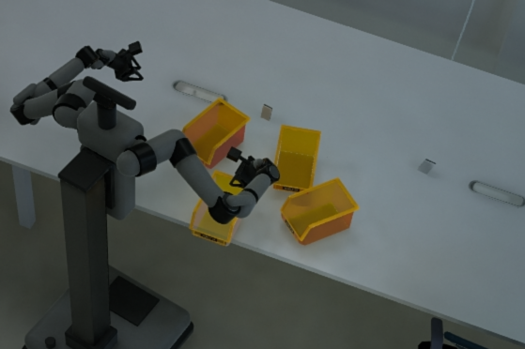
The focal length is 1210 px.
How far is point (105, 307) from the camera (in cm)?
437.7
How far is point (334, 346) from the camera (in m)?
4.916
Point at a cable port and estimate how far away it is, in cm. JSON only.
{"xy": [211, 97], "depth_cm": 463.1}
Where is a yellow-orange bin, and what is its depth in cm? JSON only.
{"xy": [318, 204], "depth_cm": 435.9}
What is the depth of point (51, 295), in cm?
491.8
